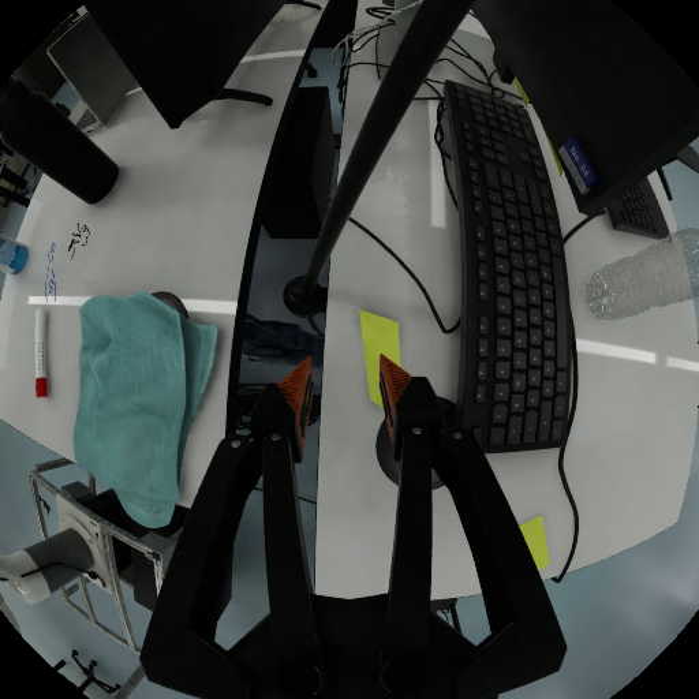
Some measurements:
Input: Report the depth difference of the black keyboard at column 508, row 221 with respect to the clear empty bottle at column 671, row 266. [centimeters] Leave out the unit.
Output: 11.1
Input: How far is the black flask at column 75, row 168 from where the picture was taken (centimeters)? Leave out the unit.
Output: 22.5
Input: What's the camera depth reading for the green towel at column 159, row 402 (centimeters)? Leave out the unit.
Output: 24.9
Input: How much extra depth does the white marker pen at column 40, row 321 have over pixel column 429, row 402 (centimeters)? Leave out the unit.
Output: 13.5
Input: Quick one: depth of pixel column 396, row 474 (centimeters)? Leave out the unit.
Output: 25.4
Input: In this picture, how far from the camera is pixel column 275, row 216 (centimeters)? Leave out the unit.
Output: 92.2
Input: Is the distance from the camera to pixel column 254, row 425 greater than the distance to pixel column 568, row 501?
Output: No
